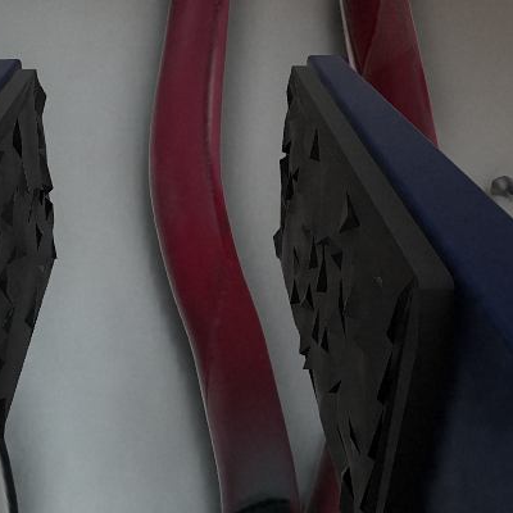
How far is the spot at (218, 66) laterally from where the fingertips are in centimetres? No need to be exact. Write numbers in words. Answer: right by one centimetre
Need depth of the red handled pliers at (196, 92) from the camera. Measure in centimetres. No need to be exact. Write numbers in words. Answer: fourteen centimetres
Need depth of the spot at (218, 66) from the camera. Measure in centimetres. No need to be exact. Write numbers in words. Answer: fourteen centimetres
